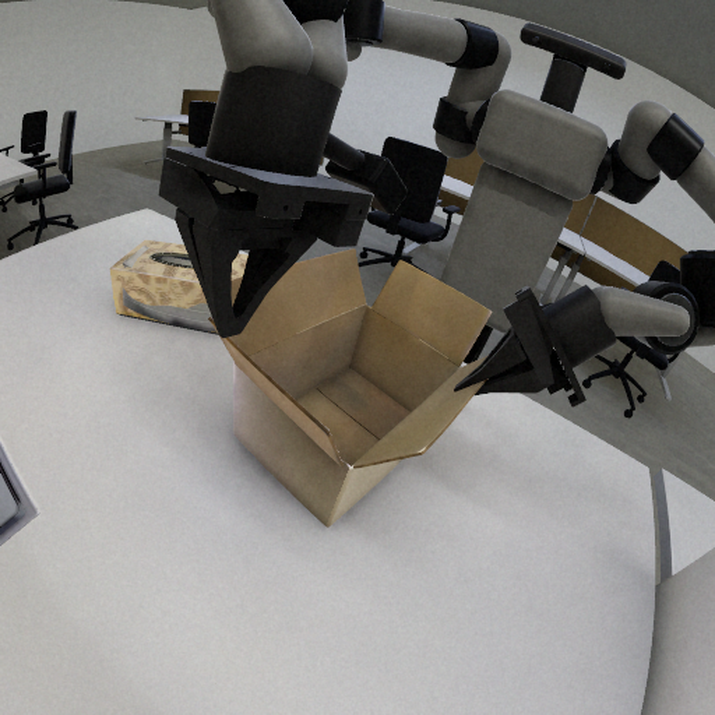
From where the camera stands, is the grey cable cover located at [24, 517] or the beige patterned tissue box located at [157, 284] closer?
The grey cable cover
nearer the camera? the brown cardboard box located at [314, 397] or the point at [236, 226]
The point at [236, 226]
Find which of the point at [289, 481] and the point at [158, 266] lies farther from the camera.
The point at [158, 266]
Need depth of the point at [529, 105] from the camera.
~419 mm
